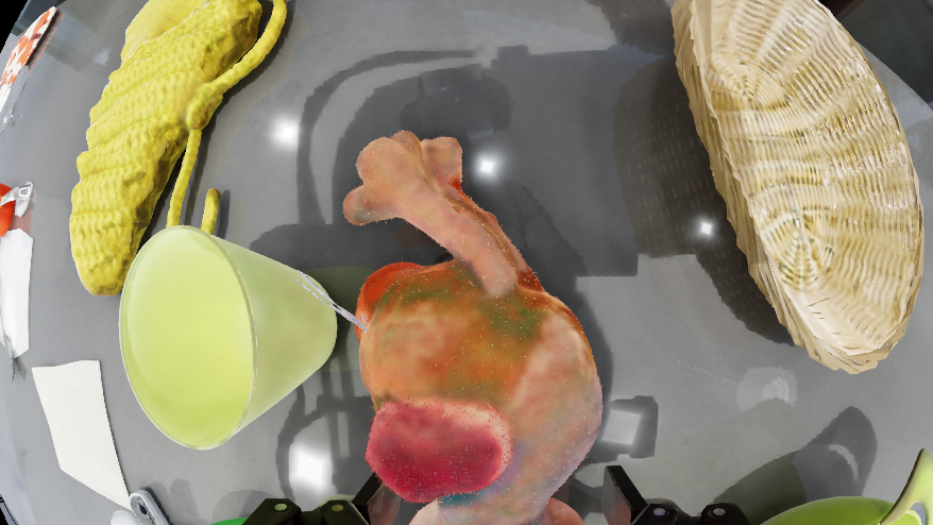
TCP move to the wicker basket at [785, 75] (L/R, U/D, F/B)	182 mm right, 217 mm up, 20 mm forward
the off-white napkin at [87, 379] distance along gripper axis	18 mm
fingertip distance (pixel [734, 85])	245 mm
end effector tip to pixel [214, 200] distance	207 mm
left or right from the fingertips to the off-white napkin at [87, 379]	left
sideways and up-down gripper shift to pixel [735, 154]	130 mm right, 155 mm up
forward gap from the fingertips along the tool axis to pixel [735, 154]	24 mm
